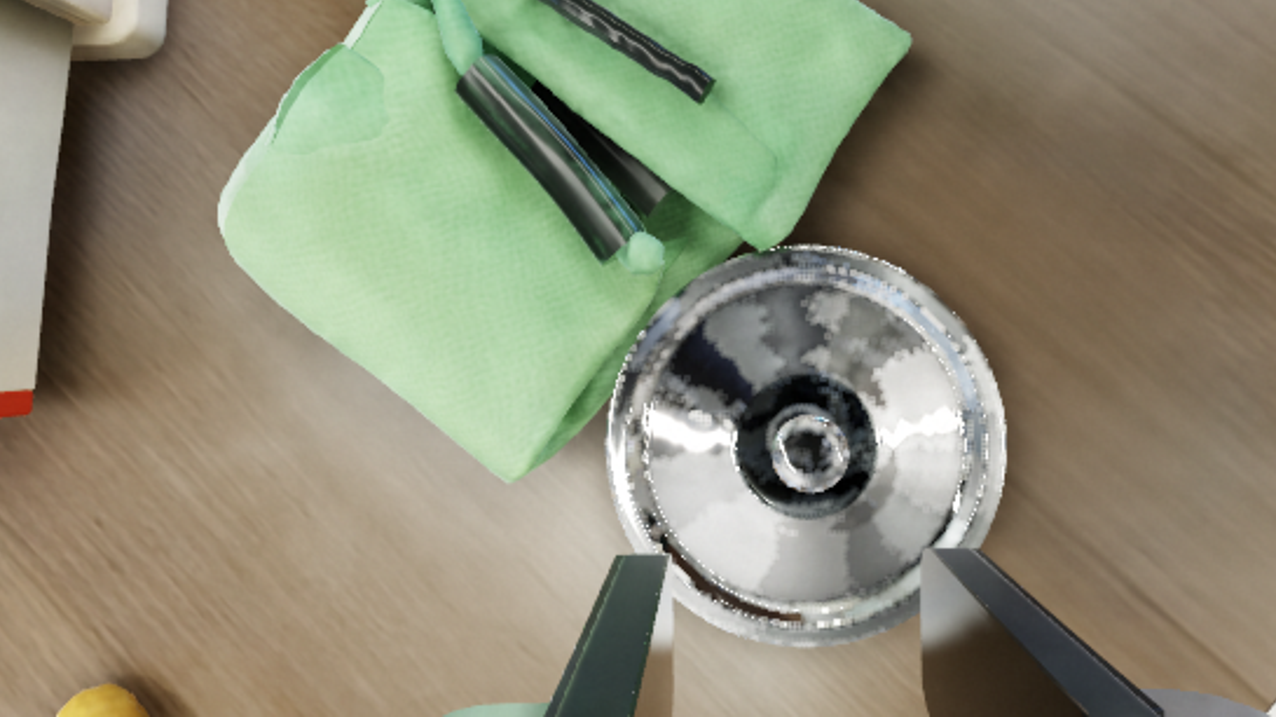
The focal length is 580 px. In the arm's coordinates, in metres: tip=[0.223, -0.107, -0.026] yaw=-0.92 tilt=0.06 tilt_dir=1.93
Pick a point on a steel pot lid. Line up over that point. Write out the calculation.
Steel pot lid: pixel (719, 467)
Spot straight below the gripper: (782, 497)
Gap right in the picture ~ -0.015 m
Gap up in the picture ~ 0.007 m
Picture right, in the arm's axes = (cos(yaw), sin(yaw)) = (cos(-0.92), sin(-0.92)) = (0.606, -0.796)
Picture up, in the arm's axes = (-sin(yaw), cos(yaw)) = (0.796, 0.606)
Move = gap right * picture right + gap up * picture up = -0.015 * (0.606, -0.796) + 0.007 * (0.796, 0.606) = (-0.004, 0.016) m
Goal = tip + move = (0.223, -0.107) + (-0.004, 0.016) = (0.219, -0.091) m
Distance to move = sqrt((-0.004)**2 + 0.016**2) = 0.016 m
Lined up before moving (within 0.02 m)? 0.016 < 0.02, so yes
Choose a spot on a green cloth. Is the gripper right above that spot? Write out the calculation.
Green cloth: pixel (546, 169)
Spot straight below the gripper: (782, 497)
Gap right in the picture ~ -0.052 m
Gap up in the picture ~ 0.076 m
Picture right, in the arm's axes = (cos(yaw), sin(yaw)) = (cos(-0.92), sin(-0.92)) = (0.606, -0.796)
Picture up, in the arm's axes = (-sin(yaw), cos(yaw)) = (0.796, 0.606)
Move = gap right * picture right + gap up * picture up = -0.052 * (0.606, -0.796) + 0.076 * (0.796, 0.606) = (0.029, 0.087) m
Goal = tip + move = (0.223, -0.107) + (0.029, 0.087) = (0.252, -0.020) m
Distance to move = sqrt(0.029**2 + 0.087**2) = 0.092 m
Lined up (within 0.02 m)? 0.092 >= 0.02, so no
